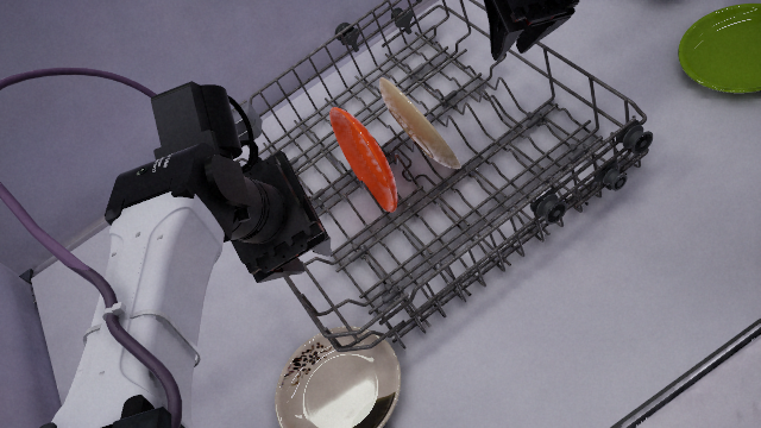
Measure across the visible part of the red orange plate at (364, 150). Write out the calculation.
Actual size ≈ 14.4 cm
Edges: (335, 107), (395, 207)
Size in the image = √((395 - 335)² + (207 - 107)²) = 117 px
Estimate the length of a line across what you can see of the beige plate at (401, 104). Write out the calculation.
Actual size ≈ 14.1 cm
Edges: (379, 84), (454, 168)
Size in the image = √((454 - 379)² + (168 - 84)²) = 113 px
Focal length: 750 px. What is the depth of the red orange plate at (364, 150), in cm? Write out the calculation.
Depth = focal length · actual size / size in the image = 750 · 14.4 / 117 = 92.3 cm
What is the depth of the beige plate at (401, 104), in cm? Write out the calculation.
Depth = focal length · actual size / size in the image = 750 · 14.1 / 113 = 93.6 cm
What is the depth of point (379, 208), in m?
0.98
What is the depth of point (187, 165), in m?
0.51
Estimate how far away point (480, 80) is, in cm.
106.5
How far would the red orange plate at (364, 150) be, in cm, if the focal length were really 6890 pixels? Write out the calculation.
Depth = focal length · actual size / size in the image = 6890 · 14.4 / 117 = 848.0 cm
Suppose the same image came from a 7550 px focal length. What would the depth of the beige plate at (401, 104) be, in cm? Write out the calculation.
Depth = focal length · actual size / size in the image = 7550 · 14.1 / 113 = 942.1 cm
